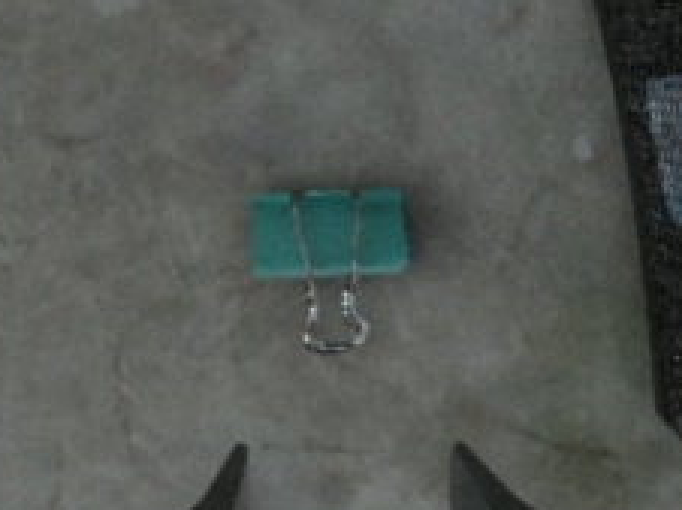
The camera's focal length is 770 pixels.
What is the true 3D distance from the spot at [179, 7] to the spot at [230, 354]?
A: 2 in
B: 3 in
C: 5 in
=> C
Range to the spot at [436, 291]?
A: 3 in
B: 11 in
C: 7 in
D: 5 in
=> B
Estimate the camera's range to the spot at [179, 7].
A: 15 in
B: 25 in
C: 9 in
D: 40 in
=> C
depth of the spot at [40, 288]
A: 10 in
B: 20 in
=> A
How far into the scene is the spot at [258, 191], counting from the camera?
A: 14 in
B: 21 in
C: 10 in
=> C
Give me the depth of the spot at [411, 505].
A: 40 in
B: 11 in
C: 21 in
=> B
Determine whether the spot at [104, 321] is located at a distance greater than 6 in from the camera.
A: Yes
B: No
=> A
